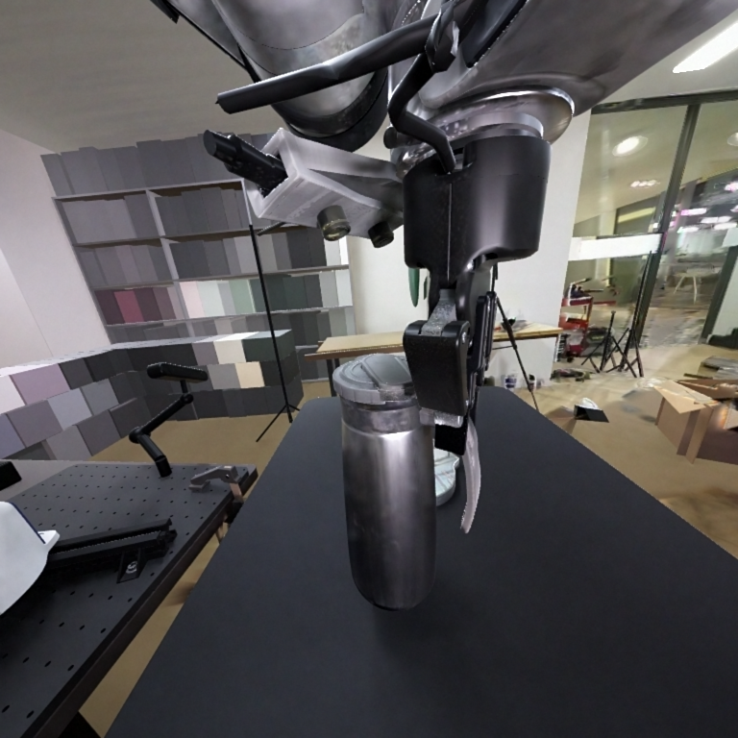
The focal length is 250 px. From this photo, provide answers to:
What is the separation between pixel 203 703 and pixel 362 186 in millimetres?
452

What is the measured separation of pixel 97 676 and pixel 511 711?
43.3 centimetres

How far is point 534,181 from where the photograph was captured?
0.11 meters

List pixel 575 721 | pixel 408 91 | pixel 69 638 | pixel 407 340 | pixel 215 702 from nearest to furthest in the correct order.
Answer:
pixel 408 91 → pixel 407 340 → pixel 575 721 → pixel 215 702 → pixel 69 638

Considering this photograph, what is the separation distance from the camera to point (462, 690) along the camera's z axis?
0.740 feet

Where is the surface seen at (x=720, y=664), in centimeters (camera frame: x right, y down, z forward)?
(32.2, 27.1, 22.8)

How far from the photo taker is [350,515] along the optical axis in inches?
9.07

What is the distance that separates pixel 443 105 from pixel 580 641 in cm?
44.7

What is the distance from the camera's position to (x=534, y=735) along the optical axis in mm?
201

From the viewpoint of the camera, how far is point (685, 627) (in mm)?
253

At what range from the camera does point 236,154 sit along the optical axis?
9.9cm

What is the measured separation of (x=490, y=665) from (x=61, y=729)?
0.43 m

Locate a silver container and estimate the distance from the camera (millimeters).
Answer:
(381, 443), 189 millimeters

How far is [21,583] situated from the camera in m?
0.29

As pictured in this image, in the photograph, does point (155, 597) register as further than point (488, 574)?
Yes

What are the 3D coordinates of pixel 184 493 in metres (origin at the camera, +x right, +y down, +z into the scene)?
(-0.368, 0.249, 0.498)

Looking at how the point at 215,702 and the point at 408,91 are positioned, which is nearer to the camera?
the point at 408,91

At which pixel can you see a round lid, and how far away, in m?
(379,375), 0.186 m

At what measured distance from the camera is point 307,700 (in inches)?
8.95
